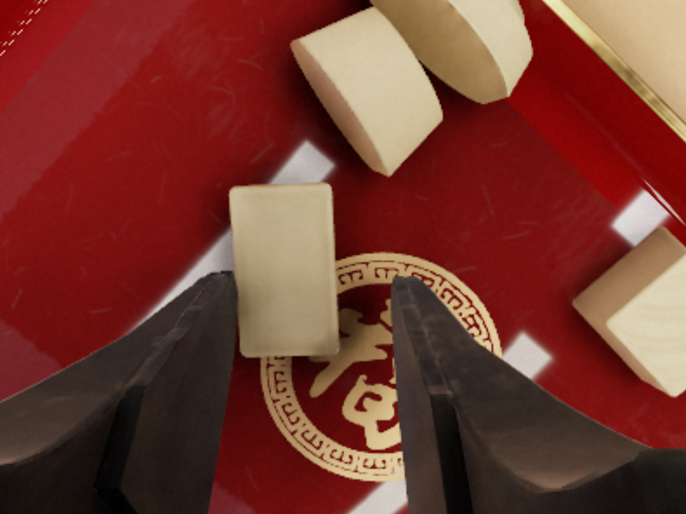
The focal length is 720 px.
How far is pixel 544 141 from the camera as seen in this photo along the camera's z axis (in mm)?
158

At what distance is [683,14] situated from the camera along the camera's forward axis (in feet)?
0.508

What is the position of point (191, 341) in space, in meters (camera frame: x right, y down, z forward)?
(-0.023, 0.013, 0.113)

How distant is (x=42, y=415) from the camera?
0.266 feet

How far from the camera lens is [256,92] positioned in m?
0.155

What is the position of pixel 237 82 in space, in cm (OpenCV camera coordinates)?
(-2.3, -3.8, 15.5)

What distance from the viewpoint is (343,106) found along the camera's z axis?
0.470 ft

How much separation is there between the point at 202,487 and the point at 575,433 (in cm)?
7.1

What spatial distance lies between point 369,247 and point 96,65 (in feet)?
0.237

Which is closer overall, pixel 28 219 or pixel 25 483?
pixel 25 483

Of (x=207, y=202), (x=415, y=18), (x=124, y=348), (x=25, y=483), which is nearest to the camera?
(x=25, y=483)

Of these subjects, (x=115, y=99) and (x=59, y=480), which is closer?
(x=59, y=480)

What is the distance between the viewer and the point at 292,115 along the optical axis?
6.17 inches

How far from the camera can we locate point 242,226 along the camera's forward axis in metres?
0.149

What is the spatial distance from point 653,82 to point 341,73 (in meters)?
0.075

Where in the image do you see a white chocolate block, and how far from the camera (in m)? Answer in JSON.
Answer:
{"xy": [277, 315], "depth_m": 0.154}

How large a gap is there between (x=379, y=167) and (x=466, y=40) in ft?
0.098

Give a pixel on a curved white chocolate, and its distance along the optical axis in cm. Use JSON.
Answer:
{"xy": [440, 32], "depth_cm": 13.8}

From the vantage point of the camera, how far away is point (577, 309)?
0.166m
